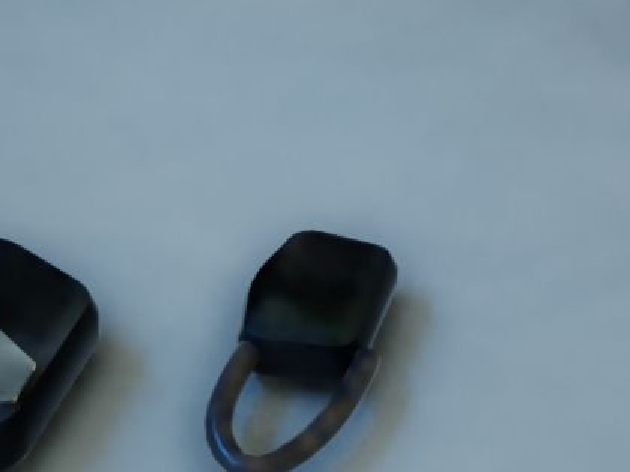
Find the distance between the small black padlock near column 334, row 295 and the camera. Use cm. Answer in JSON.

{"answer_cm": 35.5}

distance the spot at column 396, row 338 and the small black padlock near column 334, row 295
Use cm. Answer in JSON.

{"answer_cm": 1.4}

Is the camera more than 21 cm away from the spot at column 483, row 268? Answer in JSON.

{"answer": true}

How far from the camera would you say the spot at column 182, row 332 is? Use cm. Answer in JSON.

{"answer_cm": 36.5}

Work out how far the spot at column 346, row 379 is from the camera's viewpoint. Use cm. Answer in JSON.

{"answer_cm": 34.4}

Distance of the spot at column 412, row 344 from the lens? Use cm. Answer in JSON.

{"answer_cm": 36.2}

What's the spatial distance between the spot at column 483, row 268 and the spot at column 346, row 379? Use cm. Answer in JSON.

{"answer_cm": 4.2}

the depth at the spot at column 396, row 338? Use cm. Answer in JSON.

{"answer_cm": 36.3}

